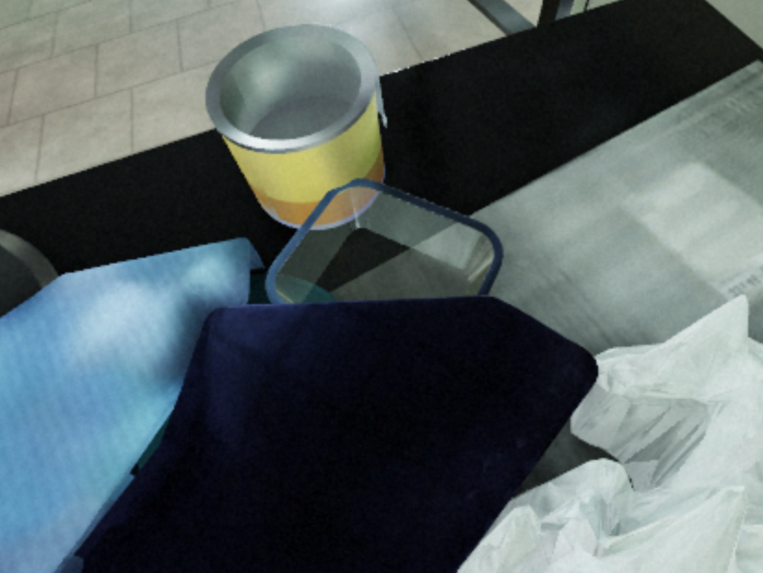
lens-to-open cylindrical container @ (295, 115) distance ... 24.4 centimetres
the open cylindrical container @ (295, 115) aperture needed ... 7.6 centimetres
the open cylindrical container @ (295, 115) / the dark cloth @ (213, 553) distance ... 19.9 centimetres
